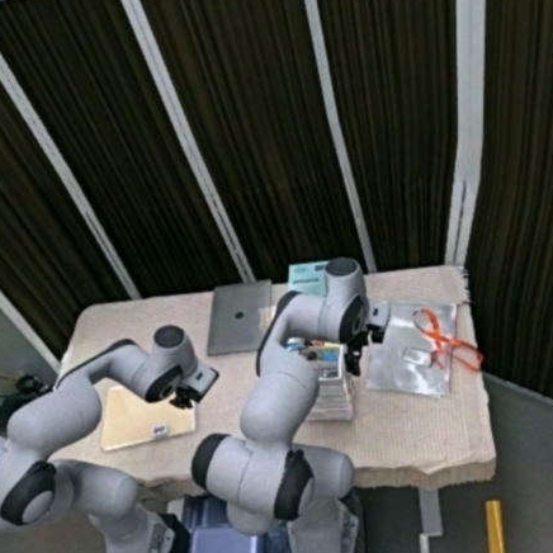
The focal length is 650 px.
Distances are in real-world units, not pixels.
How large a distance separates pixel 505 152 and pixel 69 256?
1606 millimetres

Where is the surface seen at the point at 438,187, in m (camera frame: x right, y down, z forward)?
(0.524, -0.289, 2.104)

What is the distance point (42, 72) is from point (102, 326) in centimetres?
85.7

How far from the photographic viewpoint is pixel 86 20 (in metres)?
1.894

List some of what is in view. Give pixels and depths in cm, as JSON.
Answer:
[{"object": "gray laptop", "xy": [232, 330], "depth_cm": 216.2}, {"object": "orange lanyard", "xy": [431, 358], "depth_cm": 191.3}, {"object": "gray zip bag", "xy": [384, 376], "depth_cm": 191.9}]

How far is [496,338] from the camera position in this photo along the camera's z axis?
236.6 cm

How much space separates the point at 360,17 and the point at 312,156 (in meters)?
0.585

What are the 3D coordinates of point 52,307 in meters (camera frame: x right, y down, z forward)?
(-0.879, 0.124, 2.576)

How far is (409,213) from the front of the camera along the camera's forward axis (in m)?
2.286

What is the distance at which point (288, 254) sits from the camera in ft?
9.091

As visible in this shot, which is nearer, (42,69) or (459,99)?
(459,99)

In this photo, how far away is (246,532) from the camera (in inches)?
44.59

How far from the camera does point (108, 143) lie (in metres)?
2.210

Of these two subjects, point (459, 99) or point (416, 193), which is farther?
point (416, 193)

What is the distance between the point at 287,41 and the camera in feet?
6.636

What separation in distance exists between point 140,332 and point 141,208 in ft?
1.591

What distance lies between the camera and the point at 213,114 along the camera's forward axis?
2133 millimetres

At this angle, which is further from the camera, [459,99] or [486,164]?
[486,164]
